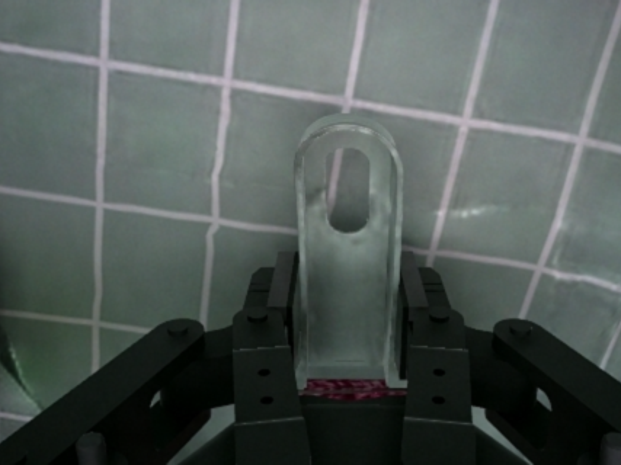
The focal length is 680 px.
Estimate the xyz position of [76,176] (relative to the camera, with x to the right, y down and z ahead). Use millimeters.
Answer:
(-78, -19, 230)

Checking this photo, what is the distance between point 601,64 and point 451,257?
7.9 cm

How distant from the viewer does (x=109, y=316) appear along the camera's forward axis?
0.251m

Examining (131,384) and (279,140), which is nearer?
(131,384)

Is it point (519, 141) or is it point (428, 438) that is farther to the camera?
point (519, 141)

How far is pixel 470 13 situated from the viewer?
0.205 m

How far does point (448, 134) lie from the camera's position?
220 millimetres

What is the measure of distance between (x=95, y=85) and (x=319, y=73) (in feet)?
0.232

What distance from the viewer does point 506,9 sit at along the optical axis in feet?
0.670

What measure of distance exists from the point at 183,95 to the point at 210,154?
2.1 cm

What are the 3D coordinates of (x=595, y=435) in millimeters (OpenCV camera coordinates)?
(55, 39, 131)

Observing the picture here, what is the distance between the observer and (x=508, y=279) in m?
0.242

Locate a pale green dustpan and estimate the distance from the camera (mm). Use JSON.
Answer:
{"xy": [365, 271], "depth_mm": 193}

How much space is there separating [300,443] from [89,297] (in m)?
0.157

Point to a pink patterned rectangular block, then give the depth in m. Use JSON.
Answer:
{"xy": [336, 381], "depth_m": 0.234}

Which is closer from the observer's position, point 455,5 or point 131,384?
point 131,384

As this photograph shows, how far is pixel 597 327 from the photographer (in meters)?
0.242

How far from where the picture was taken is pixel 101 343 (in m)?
0.256

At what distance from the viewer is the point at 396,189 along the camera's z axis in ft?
0.549
